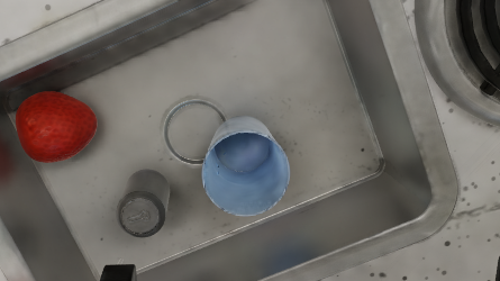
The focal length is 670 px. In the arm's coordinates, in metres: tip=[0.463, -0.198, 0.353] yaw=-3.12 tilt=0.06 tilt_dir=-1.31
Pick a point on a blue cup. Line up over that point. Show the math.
Blue cup: pixel (242, 187)
Spot straight below the gripper: (248, 99)
Error right in the picture ≈ -0.006 m
Error up in the picture ≈ -0.049 m
Picture right, in the arm's axes = (cos(yaw), sin(yaw)) = (cos(-3.12), sin(-3.12)) = (-1.000, -0.022)
Picture up, in the arm's axes = (-sin(yaw), cos(yaw)) = (0.022, -1.000)
Move = error right * picture right + error up * picture up = -0.006 * (-1.000, -0.022) + (-0.049) * (0.022, -1.000) = (0.005, 0.049) m
Target = tip + move = (0.463, -0.198) + (0.005, 0.049) = (0.468, -0.149) m
Distance to move = sqrt(0.005^2 + 0.049^2) = 0.049 m
Lined up already (within 0.02 m)? 0.049 >= 0.02, so no
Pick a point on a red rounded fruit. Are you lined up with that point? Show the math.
Red rounded fruit: pixel (46, 117)
Spot straight below the gripper: (248, 99)
Error right in the picture ≈ -0.117 m
Error up in the picture ≈ -0.002 m
Picture right, in the arm's axes = (cos(yaw), sin(yaw)) = (cos(-3.12), sin(-3.12)) = (-1.000, -0.022)
Picture up, in the arm's axes = (-sin(yaw), cos(yaw)) = (0.022, -1.000)
Move = error right * picture right + error up * picture up = -0.117 * (-1.000, -0.022) + (-0.002) * (0.022, -1.000) = (0.117, 0.005) m
Target = tip + move = (0.463, -0.198) + (0.117, 0.005) = (0.580, -0.193) m
Distance to move = sqrt(0.117^2 + 0.005^2) = 0.117 m
Lined up (within 0.02 m)? 0.117 >= 0.02, so no
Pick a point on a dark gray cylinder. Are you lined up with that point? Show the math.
Dark gray cylinder: pixel (135, 220)
Spot straight below the gripper: (248, 99)
Error right in the picture ≈ -0.068 m
Error up in the picture ≈ -0.060 m
Picture right, in the arm's axes = (cos(yaw), sin(yaw)) = (cos(-3.12), sin(-3.12)) = (-1.000, -0.022)
Picture up, in the arm's axes = (-sin(yaw), cos(yaw)) = (0.022, -1.000)
Move = error right * picture right + error up * picture up = -0.068 * (-1.000, -0.022) + (-0.060) * (0.022, -1.000) = (0.067, 0.061) m
Target = tip + move = (0.463, -0.198) + (0.067, 0.061) = (0.530, -0.137) m
Distance to move = sqrt(0.067^2 + 0.061^2) = 0.091 m
Lined up (within 0.02 m)? 0.091 >= 0.02, so no
